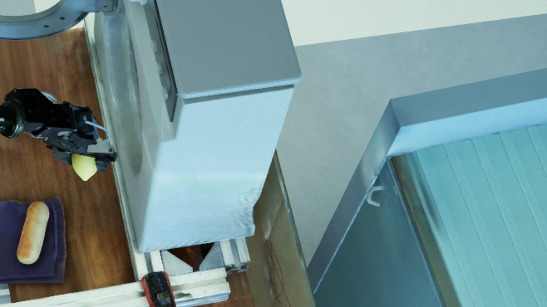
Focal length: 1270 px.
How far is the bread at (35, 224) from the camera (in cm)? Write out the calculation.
Physical size ≈ 9.8 cm
Endpoints: (25, 263), (41, 201)
Size in pixels = √((41 − 25)² + (263 − 201)²) = 64 px
Depth = focal length × physical size / size in pixels = 1270 × 9.8 / 64 = 194.5 cm
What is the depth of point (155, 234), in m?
1.756
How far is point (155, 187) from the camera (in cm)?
161.3
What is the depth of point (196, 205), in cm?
168.9
